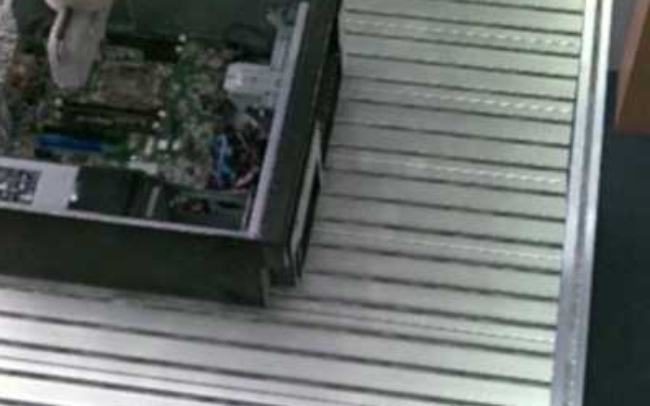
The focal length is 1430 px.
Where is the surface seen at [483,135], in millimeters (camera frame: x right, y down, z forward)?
(219, -93, 1973)

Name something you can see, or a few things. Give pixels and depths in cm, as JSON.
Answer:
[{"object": "ram stick", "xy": [143, 123], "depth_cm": 194.8}]

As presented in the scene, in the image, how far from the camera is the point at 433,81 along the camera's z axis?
2026mm

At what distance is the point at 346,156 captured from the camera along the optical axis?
196.1 centimetres

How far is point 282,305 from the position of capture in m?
1.839

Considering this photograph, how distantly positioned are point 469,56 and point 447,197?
0.242m

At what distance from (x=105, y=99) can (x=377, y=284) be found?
469 millimetres

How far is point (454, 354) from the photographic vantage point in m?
1.792

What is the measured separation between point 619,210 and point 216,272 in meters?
1.323

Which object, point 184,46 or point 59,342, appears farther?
point 184,46

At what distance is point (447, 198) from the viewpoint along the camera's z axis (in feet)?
6.292

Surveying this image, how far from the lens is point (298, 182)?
1747 mm

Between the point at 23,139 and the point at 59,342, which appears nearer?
the point at 59,342

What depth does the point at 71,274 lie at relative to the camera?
1.840 metres

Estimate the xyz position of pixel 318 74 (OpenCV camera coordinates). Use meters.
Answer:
(-0.008, -0.163, 1.819)

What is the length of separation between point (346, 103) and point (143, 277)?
400mm

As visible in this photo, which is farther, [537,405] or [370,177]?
[370,177]

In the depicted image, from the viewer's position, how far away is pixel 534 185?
192.4cm
